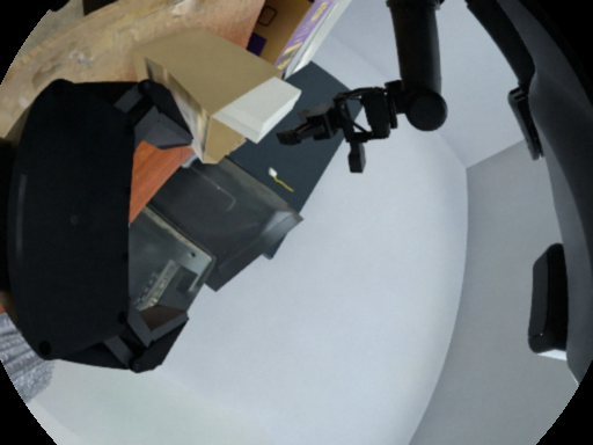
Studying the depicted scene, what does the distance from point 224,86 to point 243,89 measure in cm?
2.1

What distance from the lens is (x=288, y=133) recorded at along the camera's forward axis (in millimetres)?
402

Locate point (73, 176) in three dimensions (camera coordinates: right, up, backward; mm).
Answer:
(-64, 13, -41)

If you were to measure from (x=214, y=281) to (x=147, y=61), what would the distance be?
48.7cm

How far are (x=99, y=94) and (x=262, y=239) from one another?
0.562 meters

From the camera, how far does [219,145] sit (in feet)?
1.088

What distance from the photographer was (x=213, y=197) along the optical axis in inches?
22.88

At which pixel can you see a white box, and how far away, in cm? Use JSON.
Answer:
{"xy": [269, 104], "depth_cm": 20.5}

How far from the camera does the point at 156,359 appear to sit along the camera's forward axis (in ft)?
0.286

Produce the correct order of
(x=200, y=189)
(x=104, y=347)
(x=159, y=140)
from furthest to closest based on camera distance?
(x=200, y=189), (x=159, y=140), (x=104, y=347)

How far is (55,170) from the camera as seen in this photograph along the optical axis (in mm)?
34

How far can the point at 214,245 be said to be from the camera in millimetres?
550

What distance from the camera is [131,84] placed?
0.237ft

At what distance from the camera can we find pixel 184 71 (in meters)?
0.169

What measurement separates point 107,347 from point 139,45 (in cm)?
28.5

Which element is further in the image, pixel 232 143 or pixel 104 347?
pixel 232 143

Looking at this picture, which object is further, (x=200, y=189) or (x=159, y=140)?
(x=200, y=189)

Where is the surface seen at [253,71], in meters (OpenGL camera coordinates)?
(-0.049, 0.171, -0.212)
